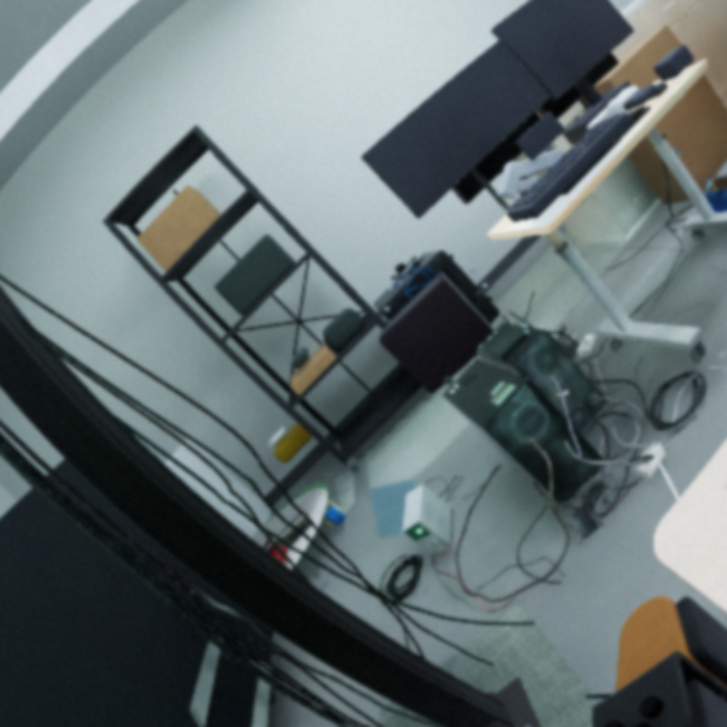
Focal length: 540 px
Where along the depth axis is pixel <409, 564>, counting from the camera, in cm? 173.2 cm
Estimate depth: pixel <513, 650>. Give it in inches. 43.8 in
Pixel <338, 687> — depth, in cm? 150.4 cm
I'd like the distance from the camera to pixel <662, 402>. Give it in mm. 1303 mm
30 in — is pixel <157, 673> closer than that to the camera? no
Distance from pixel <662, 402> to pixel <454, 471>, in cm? 91.1 cm
